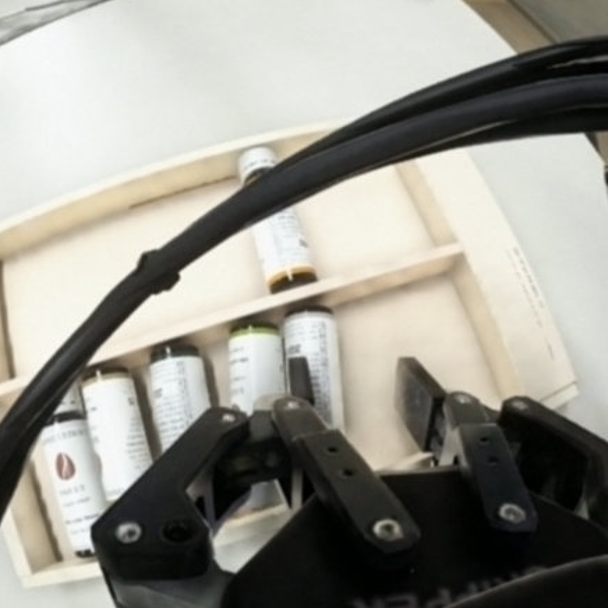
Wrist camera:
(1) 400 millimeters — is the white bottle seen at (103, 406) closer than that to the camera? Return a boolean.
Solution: True
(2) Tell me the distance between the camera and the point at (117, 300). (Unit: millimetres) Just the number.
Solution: 71
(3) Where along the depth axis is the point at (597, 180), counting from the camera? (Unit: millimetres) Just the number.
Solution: 278
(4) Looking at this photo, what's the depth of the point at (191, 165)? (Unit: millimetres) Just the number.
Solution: 211
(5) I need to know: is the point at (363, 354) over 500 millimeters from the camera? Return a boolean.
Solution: False
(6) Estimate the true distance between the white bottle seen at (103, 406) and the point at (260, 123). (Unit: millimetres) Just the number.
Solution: 187
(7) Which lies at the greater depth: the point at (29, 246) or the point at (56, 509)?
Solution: point at (29, 246)
